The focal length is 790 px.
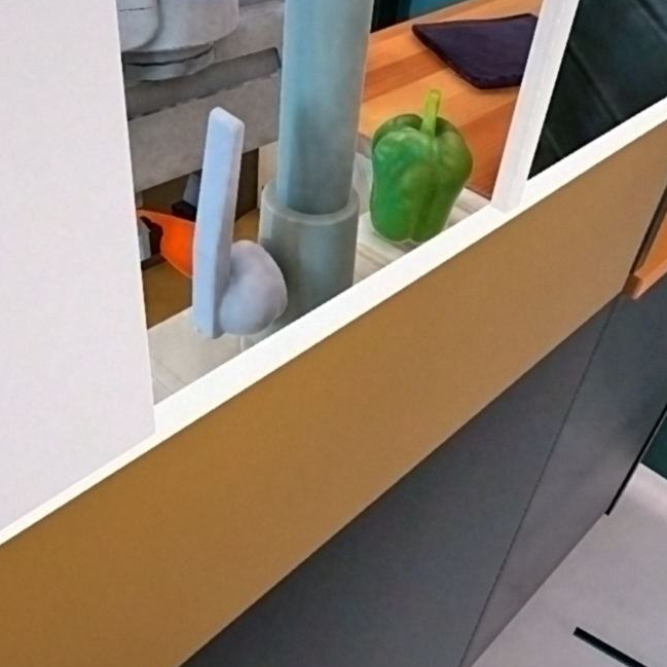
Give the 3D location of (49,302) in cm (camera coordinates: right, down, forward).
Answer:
(-4.5, -0.5, 12.5)

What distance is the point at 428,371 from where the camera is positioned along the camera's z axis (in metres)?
0.267

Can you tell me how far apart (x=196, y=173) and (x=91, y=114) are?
34.2 centimetres

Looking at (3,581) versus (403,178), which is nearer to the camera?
(3,581)

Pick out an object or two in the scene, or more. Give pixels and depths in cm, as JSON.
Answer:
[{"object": "dark purple cloth", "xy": [506, 58], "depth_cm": 57.0}, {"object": "tap spout", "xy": [318, 177], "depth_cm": 26.9}, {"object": "green bell pepper", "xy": [412, 148], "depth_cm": 36.0}, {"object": "tap lever", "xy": [254, 295], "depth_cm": 27.0}]

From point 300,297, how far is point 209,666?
0.434 feet

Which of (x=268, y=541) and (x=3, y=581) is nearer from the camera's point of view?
(x=3, y=581)

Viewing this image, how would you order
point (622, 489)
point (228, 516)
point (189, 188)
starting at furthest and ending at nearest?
point (622, 489), point (189, 188), point (228, 516)

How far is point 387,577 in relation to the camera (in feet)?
1.205

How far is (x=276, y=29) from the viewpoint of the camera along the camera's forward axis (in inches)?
16.64

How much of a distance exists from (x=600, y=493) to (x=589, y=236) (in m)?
0.563

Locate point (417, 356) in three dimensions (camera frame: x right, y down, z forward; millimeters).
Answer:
(27, 7, 253)

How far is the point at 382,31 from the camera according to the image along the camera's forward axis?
60.9cm

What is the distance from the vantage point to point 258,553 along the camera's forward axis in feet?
0.789

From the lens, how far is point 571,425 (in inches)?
20.43

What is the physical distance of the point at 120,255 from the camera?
0.132m

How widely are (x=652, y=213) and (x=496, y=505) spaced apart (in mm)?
186

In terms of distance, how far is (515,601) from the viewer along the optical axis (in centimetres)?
76.7
